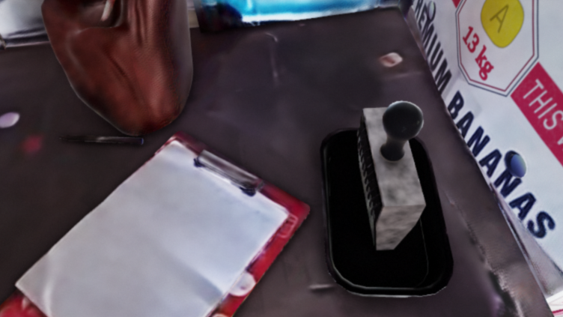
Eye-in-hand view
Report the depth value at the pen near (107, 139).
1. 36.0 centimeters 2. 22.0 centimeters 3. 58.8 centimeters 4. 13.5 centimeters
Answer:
3
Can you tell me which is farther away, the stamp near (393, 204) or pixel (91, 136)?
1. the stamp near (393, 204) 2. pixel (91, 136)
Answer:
2
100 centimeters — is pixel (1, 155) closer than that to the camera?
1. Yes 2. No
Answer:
1
